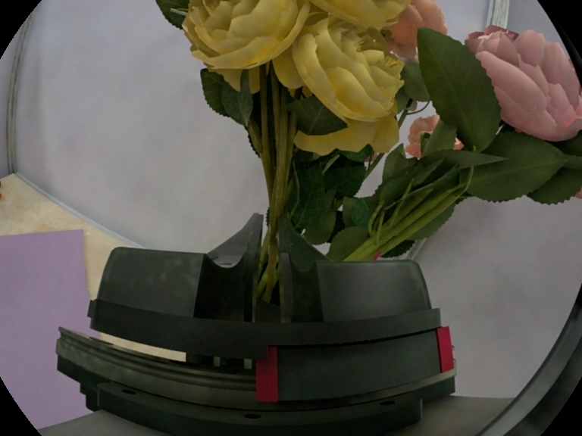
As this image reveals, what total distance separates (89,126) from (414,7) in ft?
1.84

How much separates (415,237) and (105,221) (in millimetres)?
589

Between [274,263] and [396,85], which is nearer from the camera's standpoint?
[396,85]

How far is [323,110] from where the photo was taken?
85 millimetres

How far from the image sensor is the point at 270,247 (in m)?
0.15

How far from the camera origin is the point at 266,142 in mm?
113

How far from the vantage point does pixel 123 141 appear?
1.109 feet

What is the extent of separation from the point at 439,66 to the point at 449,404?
0.10m

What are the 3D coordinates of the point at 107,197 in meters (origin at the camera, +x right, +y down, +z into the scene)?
(-0.405, -0.046, 0.389)

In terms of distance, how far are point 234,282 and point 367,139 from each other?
0.270ft

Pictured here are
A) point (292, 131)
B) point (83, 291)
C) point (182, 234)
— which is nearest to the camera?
point (292, 131)

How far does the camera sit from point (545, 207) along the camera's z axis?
136 millimetres

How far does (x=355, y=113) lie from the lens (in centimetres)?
7.8

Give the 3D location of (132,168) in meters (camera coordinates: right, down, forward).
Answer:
(-0.305, -0.096, 0.361)

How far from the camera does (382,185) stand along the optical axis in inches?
4.23

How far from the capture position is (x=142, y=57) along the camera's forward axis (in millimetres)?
273

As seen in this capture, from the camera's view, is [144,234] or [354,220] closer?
[354,220]
